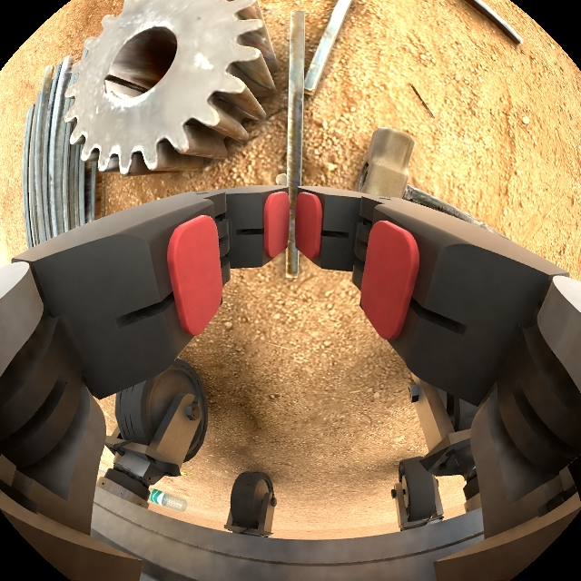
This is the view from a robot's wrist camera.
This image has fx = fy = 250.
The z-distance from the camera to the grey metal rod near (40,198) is 191 mm.
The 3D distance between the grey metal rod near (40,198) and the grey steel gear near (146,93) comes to 238 mm.
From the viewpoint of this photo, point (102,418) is 44 mm away.
